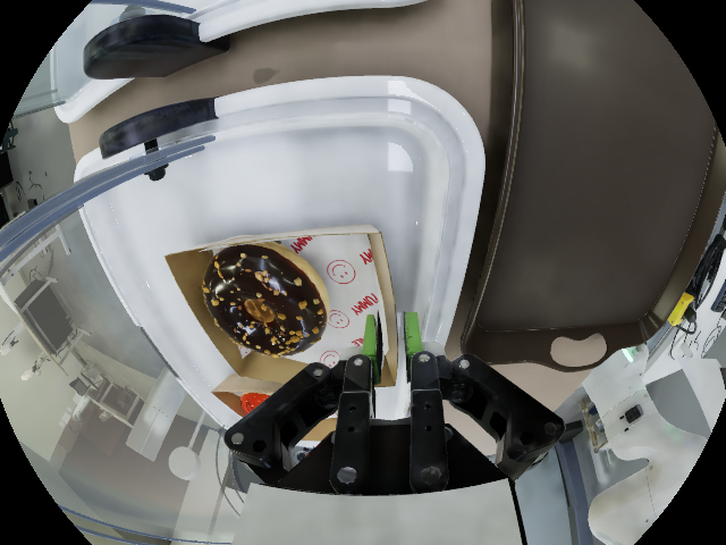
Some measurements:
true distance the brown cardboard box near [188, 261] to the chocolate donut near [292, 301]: 3 inches
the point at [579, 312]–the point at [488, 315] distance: 4 inches
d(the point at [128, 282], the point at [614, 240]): 17 inches
